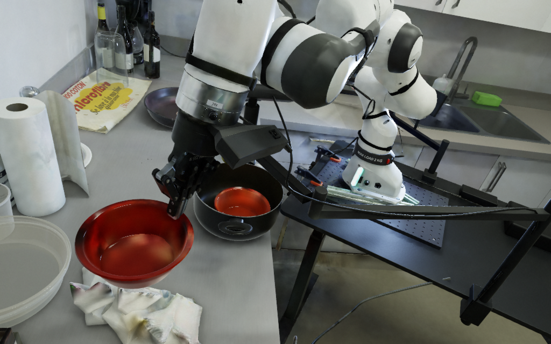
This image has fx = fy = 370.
Question: How far is the white paper towel roll @ [40, 140] located from point [505, 152]?
A) 6.4 feet
B) 13.0 feet
Answer: A

Question: Say whether point [327, 120] sits closer to the lens than the white paper towel roll @ [40, 140] does.
A) Yes
B) No
Answer: B

Question: Please identify which of point [269, 160] and point [422, 319] is nearest the camera.
A) point [269, 160]
B) point [422, 319]
Answer: A

Question: In three-dimensional space, how far apart are point [269, 160] and point [422, 319]?
A) 3.8 feet
B) 1.6 feet
C) 5.7 feet
D) 2.5 feet
Answer: C

Question: Depth estimate for point [195, 196], please.
A) 5.3 feet
B) 3.2 feet
Answer: B

Question: Quick one: point [505, 152] or point [439, 186], which is farther out from the camera?
A) point [439, 186]
B) point [505, 152]
Answer: B

Question: What's the distance between point [258, 263] and point [195, 196]?
A) 1.3 feet
B) 0.8 feet
Answer: B

Question: What depth would a depth sensor at the camera report for point [258, 263]?
A) 4.6 feet
B) 3.1 feet
Answer: B

